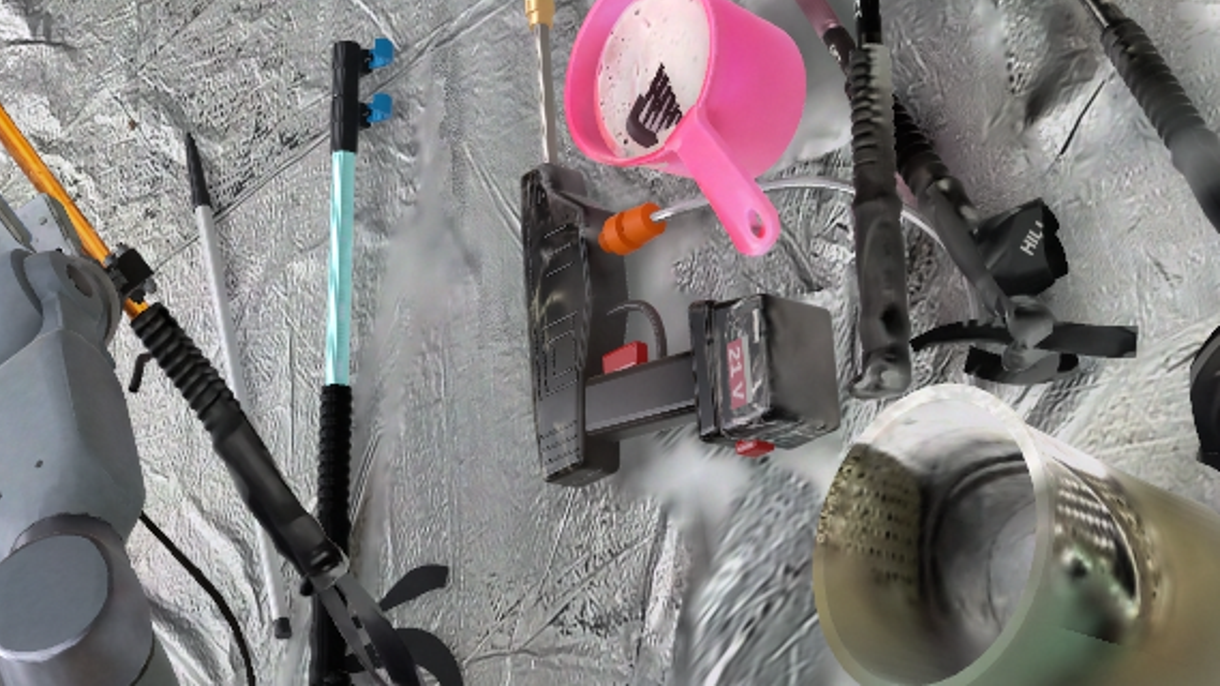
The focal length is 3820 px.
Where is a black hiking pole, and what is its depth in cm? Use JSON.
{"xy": [871, 258], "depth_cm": 247.9}
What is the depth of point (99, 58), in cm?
331.9
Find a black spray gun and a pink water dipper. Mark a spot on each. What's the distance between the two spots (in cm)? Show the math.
Black spray gun: at (599, 374), depth ≈ 271.5 cm
Pink water dipper: at (614, 56), depth ≈ 267.2 cm
Gap across the image ≈ 22.3 cm
Depth gap = 271.5 - 267.2 = 4.3 cm
Straight-line distance = sqrt(gap across the image^2 + depth gap^2) = sqrt(22.3^2 + 4.3^2) = 22.7 cm
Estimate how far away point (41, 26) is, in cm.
339.8
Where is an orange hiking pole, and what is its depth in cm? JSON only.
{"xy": [209, 393], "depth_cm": 275.6}
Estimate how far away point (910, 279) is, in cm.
254.8
